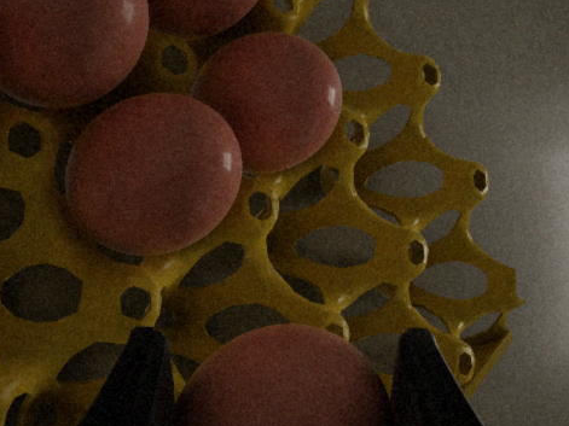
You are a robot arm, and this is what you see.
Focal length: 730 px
distance from point column 485, row 180 to the brown egg at column 156, row 149 is roughly 16 cm
distance from point column 21, row 414 to point column 492, row 217 is roughly 25 cm
Of point column 448, row 360 and the brown egg at column 156, row 149, the more distant from the viewpoint is point column 448, row 360.
From the lens, point column 492, row 217 is about 37 cm away.
The camera is separated from point column 313, row 354 by 12 cm.
Point column 367, row 216 sits 26 cm from the camera.
The difference in camera distance, point column 485, row 180 minus point column 21, row 414, is 8 cm.
